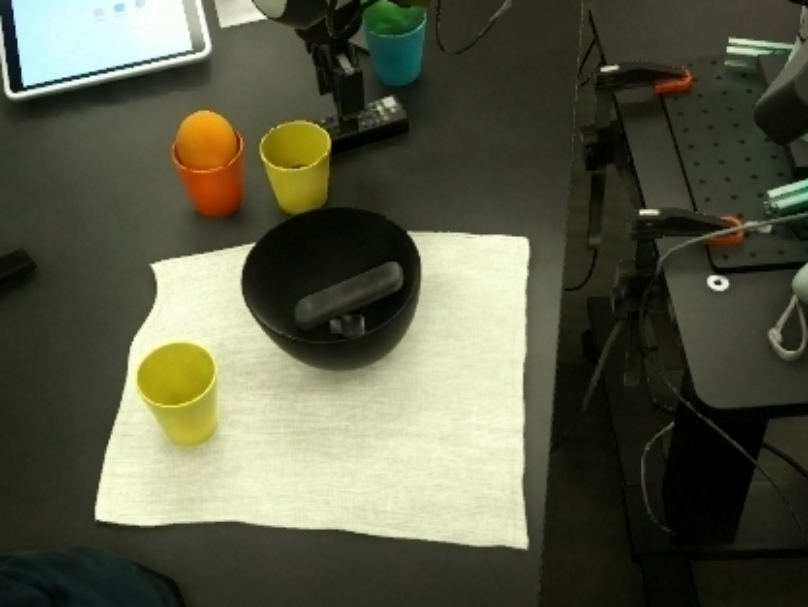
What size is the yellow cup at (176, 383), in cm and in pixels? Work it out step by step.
Actual size ≈ 10.0 cm
Opposite edges: (174, 341), (179, 445)
Size in the image = √((179 − 174)² + (445 − 341)²) = 104 px
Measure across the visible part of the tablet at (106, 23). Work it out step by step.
Actual size ≈ 26.1 cm
Opposite edges: (0, 46), (201, 3)
Size in the image = √((201 − 0)² + (46 − 3)²) = 206 px
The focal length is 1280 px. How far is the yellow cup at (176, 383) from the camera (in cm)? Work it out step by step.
Distance from the camera = focal length × actual size ÷ size in the image = 1280 × 10.0 ÷ 104 = 123.1 cm
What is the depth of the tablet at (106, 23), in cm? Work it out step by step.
Distance from the camera = focal length × actual size ÷ size in the image = 1280 × 26.1 ÷ 206 = 162.2 cm
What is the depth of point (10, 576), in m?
1.071
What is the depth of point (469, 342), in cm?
127.9
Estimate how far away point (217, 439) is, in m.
1.237
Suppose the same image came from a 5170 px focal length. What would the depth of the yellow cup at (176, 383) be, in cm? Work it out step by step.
Distance from the camera = focal length × actual size ÷ size in the image = 5170 × 10.0 ÷ 104 = 497.1 cm
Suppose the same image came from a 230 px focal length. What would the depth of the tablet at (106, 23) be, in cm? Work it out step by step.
Distance from the camera = focal length × actual size ÷ size in the image = 230 × 26.1 ÷ 206 = 29.1 cm
